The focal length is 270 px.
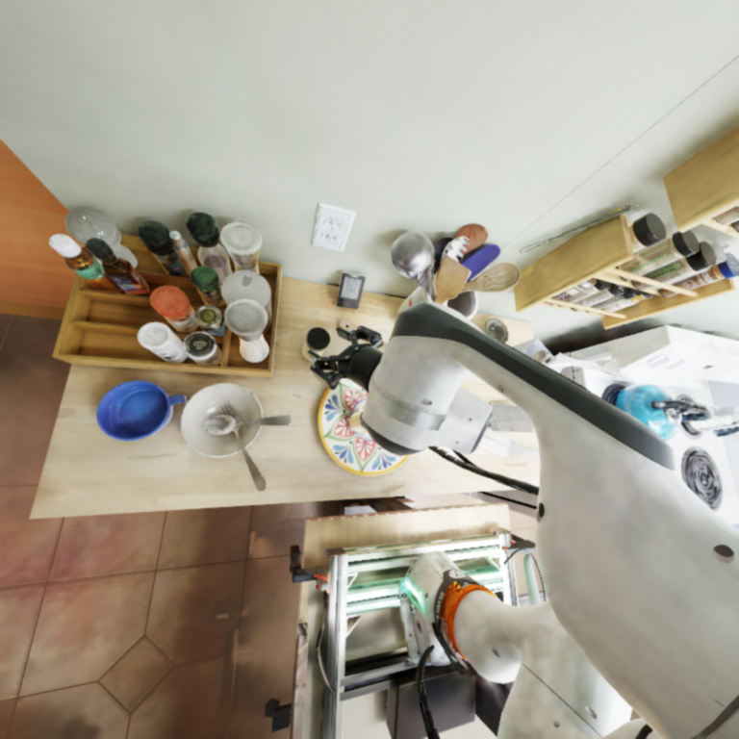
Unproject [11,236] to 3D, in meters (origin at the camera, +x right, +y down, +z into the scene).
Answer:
(-1.678, -0.624, 1.272)

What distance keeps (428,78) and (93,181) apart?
1.755 feet

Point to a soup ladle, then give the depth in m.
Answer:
[410,259], 0.502 m

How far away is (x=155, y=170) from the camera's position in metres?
0.42

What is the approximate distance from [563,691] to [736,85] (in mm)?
739

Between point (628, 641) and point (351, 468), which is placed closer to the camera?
point (628, 641)

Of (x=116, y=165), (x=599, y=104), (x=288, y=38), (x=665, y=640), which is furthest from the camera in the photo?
(x=116, y=165)

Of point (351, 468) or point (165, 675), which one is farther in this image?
point (165, 675)

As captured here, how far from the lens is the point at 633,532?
140 millimetres

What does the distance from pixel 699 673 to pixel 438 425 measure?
214 millimetres

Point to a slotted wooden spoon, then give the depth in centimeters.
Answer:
[509, 269], 59.4 centimeters

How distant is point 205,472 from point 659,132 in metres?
0.90

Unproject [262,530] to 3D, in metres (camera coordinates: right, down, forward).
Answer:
(-0.528, 0.794, 1.338)

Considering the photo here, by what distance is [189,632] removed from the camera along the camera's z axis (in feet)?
3.85

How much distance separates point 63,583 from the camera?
3.561 feet

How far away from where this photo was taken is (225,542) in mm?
1282

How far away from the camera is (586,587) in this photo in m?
0.15

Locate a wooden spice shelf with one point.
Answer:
(552, 271)

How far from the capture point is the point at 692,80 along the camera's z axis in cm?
30.5

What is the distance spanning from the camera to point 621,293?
617 mm

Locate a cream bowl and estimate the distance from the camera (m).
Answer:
(198, 407), 0.544 m
